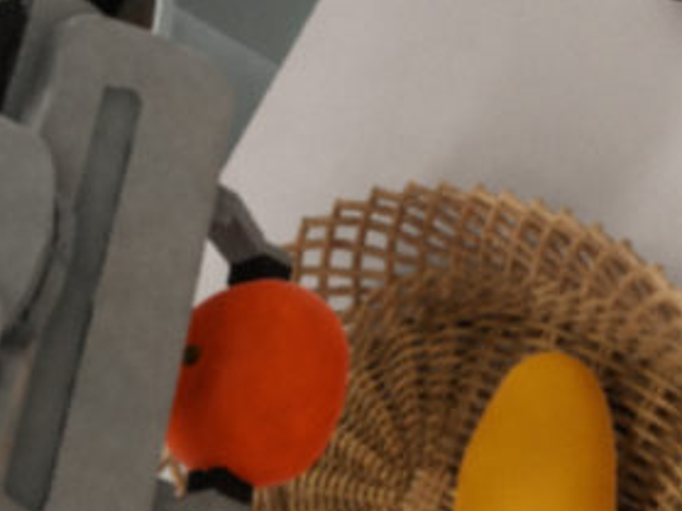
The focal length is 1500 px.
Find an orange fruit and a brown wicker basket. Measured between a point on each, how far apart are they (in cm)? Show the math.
Orange fruit: at (270, 397), depth ≈ 49.7 cm
Brown wicker basket: at (409, 495), depth ≈ 57.0 cm
Offset in the image plane ≈ 6.8 cm
Depth offset = 57.0 − 49.7 = 7.3 cm
Total distance = √(offset in the image plane² + depth offset²) = √(6.8² + 7.3²) = 10.0 cm
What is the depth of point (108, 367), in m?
0.470
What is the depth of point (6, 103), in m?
0.483
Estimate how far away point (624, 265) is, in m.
0.485
